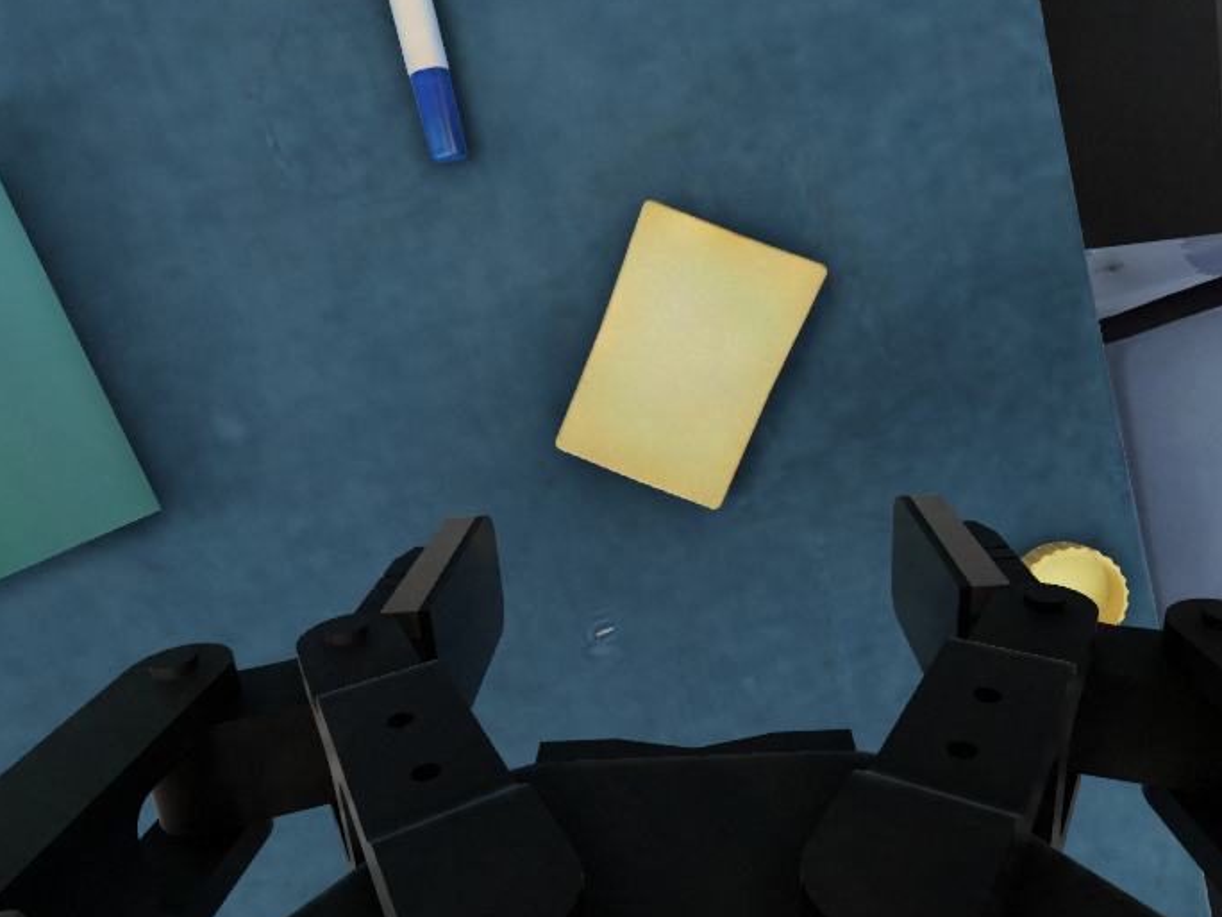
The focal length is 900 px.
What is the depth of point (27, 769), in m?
0.09
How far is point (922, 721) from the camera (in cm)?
7.8
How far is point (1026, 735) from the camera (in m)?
0.08
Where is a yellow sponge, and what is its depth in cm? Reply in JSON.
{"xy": [747, 310], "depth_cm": 33.0}
